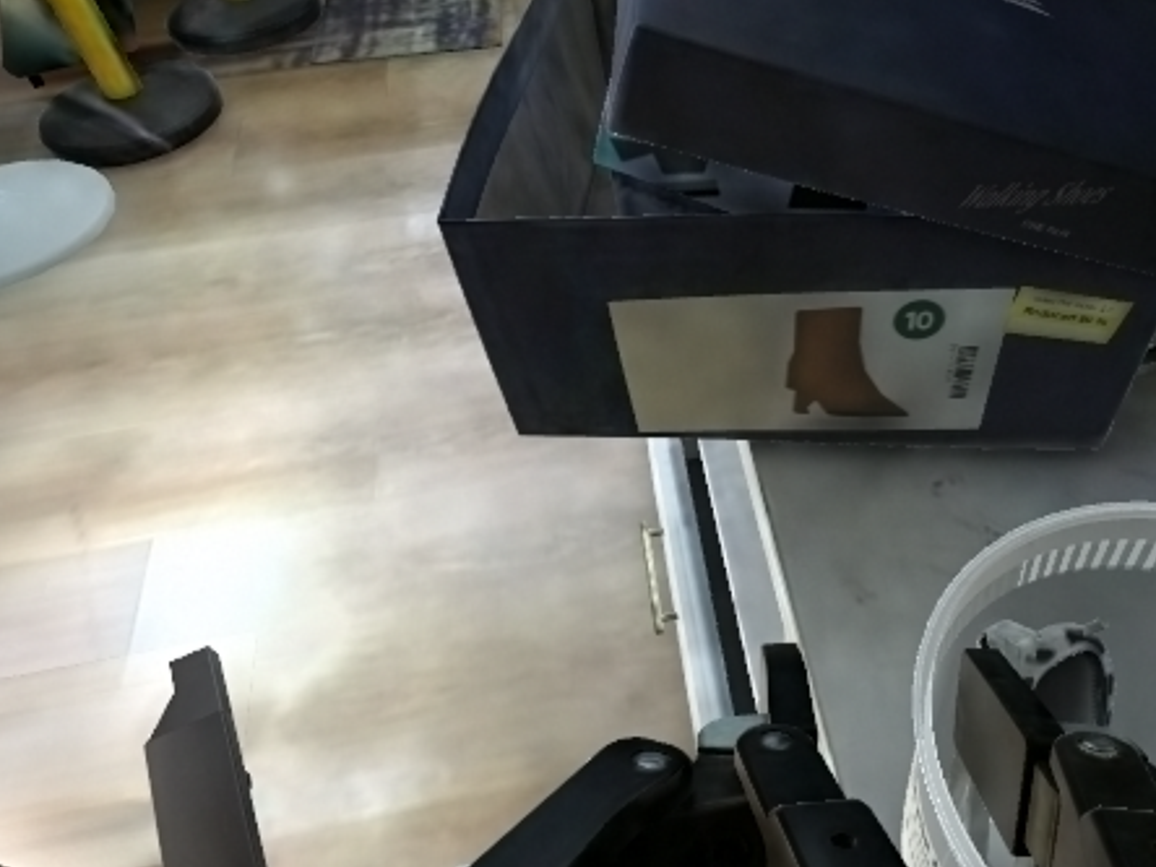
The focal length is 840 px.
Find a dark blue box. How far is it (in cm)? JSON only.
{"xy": [1014, 97], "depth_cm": 27.1}
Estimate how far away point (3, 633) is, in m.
1.08
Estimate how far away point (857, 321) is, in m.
0.33
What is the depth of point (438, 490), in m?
1.19
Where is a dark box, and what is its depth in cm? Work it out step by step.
Location: (748, 363)
Edge pixels: (466, 131), (1103, 440)
Size in the image = √((1103 - 466)² + (440 - 131)²) = 708 px
True size ≈ 30.6 cm
Depth = focal length × true size / size in the image = 840 × 30.6 / 708 = 36.3 cm
